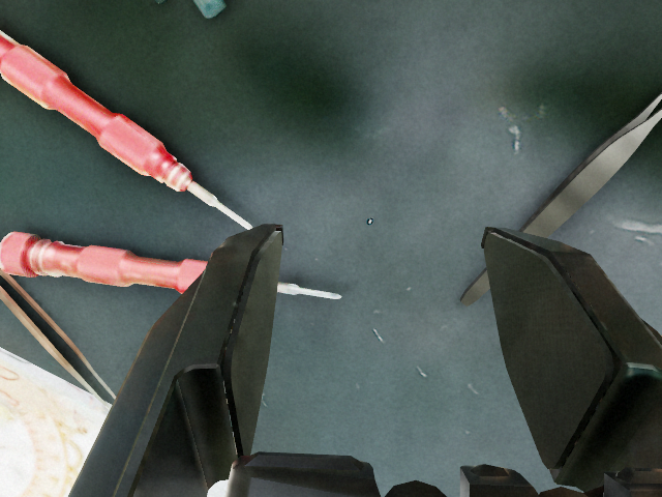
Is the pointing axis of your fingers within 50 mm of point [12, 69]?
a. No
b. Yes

a.

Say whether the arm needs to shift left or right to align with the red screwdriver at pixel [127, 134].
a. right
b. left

b.

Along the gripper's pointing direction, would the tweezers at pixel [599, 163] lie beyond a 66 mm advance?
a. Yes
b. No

b.

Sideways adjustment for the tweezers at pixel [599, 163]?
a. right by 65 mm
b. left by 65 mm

a.

